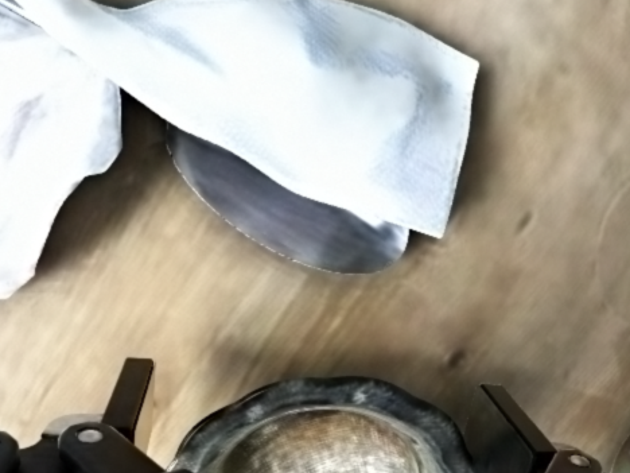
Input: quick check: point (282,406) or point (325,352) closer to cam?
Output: point (282,406)
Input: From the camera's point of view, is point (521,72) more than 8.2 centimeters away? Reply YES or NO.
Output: YES
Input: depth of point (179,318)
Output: roughly 16.6 centimeters
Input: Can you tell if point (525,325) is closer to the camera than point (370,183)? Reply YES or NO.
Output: NO
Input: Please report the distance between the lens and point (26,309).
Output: roughly 15.9 centimeters
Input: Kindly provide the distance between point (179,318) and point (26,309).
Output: roughly 4.5 centimeters
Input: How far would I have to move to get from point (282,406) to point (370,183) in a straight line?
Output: roughly 5.7 centimeters
